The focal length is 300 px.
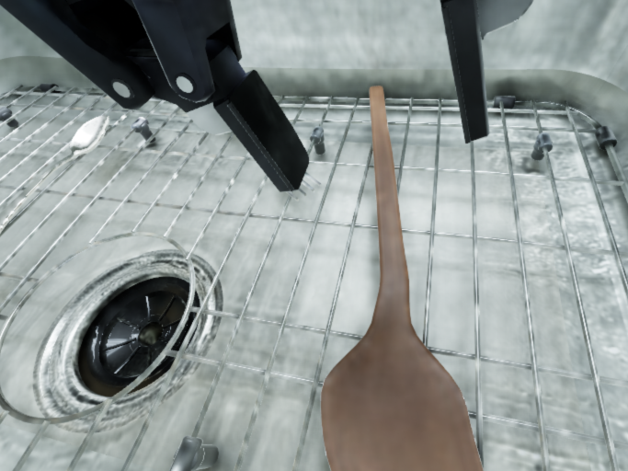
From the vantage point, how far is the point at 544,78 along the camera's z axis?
0.24m

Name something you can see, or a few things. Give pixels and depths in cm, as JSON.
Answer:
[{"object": "sink bottom grid", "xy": [187, 457], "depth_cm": 15.5}, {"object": "brown wooden spoon", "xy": [371, 428], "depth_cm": 13.4}]

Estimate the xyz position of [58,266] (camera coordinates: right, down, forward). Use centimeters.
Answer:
(-17.4, 2.1, 24.6)

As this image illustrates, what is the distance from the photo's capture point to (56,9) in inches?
3.25

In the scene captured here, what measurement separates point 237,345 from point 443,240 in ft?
0.53

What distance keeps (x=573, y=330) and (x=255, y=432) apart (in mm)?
196

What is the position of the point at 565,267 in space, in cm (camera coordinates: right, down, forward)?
(17.4, 2.2, 17.9)

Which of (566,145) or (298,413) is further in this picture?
(566,145)

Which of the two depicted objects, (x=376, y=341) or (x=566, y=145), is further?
(x=566, y=145)

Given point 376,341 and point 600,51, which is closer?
point 376,341

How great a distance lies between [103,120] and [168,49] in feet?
1.01

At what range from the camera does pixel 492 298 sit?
183mm

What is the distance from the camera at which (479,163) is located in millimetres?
243

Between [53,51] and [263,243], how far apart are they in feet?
1.23

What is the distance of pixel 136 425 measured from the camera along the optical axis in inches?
7.76

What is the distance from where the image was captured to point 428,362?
0.14 metres

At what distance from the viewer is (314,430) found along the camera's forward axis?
0.560ft

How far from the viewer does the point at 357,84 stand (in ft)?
0.99
